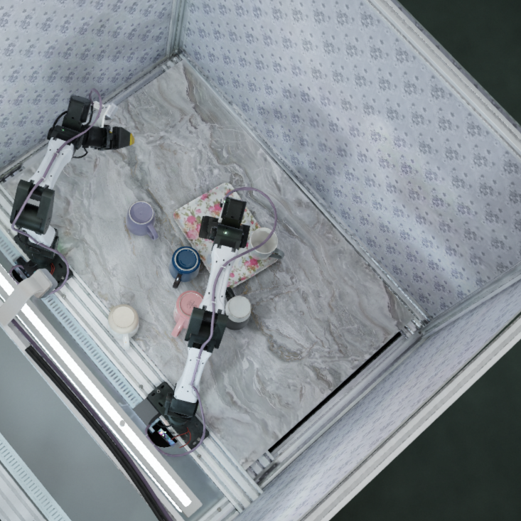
(1) How wide is the purple mug located at x=143, y=217, for grasping purposes? No need to be exact. Write numbers in words.
Solution: Nine centimetres
(2) At what distance from the camera does the cream mug located at x=119, y=323 appear? No need to be exact. Write numbers in words.
Solution: Two hundred forty-eight centimetres
